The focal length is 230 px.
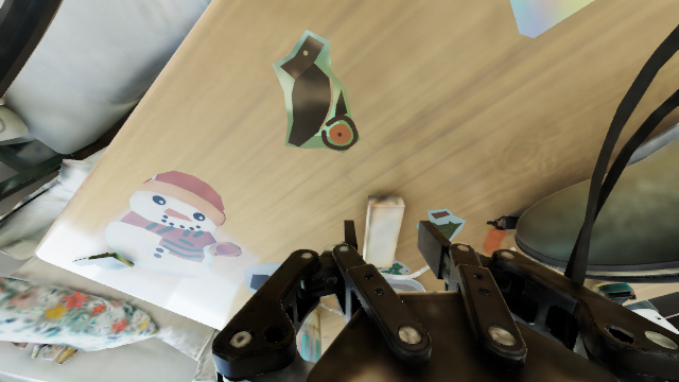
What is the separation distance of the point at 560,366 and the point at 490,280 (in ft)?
0.092

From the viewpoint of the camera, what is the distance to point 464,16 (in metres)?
0.118

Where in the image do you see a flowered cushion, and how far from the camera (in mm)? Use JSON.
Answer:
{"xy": [120, 322], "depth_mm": 920}

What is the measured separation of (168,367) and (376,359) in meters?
1.802

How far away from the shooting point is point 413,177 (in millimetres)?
176

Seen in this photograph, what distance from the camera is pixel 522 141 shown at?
159mm

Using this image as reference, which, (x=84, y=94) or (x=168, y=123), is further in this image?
(x=84, y=94)

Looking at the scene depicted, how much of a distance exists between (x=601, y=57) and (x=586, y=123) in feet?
0.134

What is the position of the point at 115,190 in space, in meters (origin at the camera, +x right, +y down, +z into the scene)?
(-0.174, 0.000, 0.180)

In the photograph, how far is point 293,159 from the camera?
166 mm

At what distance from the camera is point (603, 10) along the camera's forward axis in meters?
0.117

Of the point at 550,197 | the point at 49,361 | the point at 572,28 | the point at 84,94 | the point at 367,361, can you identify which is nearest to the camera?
the point at 367,361

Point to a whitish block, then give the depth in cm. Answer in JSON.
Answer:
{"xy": [377, 237], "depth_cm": 19.3}

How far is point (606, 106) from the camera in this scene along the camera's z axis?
0.146 m

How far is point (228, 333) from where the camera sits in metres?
0.070

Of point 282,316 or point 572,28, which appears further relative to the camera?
point 572,28

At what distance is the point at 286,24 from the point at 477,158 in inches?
5.84

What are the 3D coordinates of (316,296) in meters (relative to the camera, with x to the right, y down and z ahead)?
(-0.011, 0.051, 0.113)

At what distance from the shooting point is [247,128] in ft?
0.499
